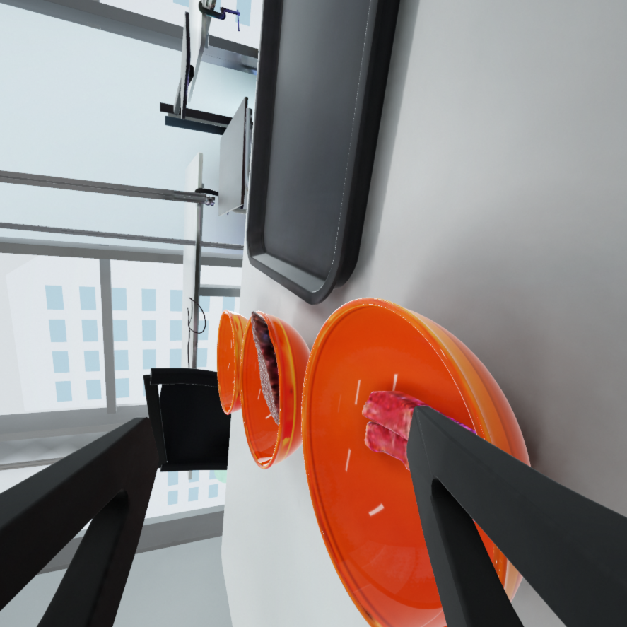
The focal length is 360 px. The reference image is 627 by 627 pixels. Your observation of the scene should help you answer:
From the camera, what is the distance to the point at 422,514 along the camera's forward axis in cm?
7.2

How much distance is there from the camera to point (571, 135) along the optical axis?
0.145m

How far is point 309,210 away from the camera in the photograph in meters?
0.371

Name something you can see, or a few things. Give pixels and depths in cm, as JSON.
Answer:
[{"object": "black tray", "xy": [307, 156], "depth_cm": 37.8}]

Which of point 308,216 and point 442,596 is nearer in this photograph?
point 442,596

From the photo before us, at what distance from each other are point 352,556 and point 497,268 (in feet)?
0.563

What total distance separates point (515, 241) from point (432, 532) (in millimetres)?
140

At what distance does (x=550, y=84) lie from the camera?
154 millimetres

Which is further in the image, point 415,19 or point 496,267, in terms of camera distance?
point 415,19

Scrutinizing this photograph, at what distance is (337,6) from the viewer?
0.322m

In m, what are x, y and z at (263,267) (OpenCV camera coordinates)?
(-0.064, -0.057, 0.447)

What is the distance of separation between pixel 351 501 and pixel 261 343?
140mm

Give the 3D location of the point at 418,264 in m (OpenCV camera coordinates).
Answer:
(0.064, -0.030, 0.223)

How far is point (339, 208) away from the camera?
311 mm

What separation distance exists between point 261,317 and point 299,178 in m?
0.182

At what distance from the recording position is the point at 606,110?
0.442 feet

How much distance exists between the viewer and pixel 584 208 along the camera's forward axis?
0.460 ft

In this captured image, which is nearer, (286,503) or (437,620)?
(437,620)
